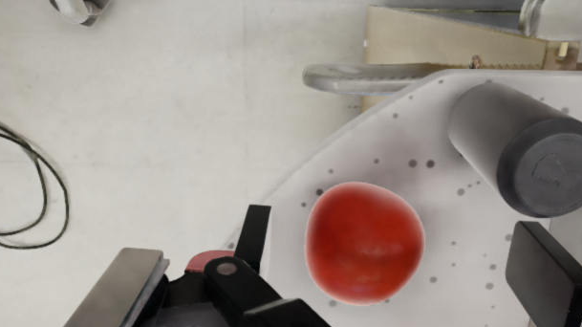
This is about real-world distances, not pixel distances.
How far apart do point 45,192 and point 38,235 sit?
0.091 metres

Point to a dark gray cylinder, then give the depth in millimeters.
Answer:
(527, 134), 123 millimeters

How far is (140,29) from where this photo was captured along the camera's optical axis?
71.5cm

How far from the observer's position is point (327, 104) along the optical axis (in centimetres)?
74.4

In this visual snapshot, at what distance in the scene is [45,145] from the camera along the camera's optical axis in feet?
2.555

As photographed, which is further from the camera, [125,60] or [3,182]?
[3,182]

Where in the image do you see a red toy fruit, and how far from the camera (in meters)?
[372, 243], 0.153 meters

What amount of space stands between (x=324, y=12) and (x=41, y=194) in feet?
1.754

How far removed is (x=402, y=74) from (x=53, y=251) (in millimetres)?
752

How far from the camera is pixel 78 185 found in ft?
2.626

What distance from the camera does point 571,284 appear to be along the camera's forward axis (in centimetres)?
12.1

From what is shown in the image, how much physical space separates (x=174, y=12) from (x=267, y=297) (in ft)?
2.194

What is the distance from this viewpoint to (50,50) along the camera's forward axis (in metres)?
0.728

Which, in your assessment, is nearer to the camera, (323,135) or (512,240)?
(512,240)

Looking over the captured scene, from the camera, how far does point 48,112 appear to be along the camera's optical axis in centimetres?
76.0

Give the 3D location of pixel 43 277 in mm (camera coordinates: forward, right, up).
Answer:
(861, -429, -198)

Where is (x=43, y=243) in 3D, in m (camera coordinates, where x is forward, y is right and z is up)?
(0.838, -0.418, -0.135)

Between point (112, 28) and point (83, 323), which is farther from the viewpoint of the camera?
point (112, 28)

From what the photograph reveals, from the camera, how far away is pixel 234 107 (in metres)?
0.750
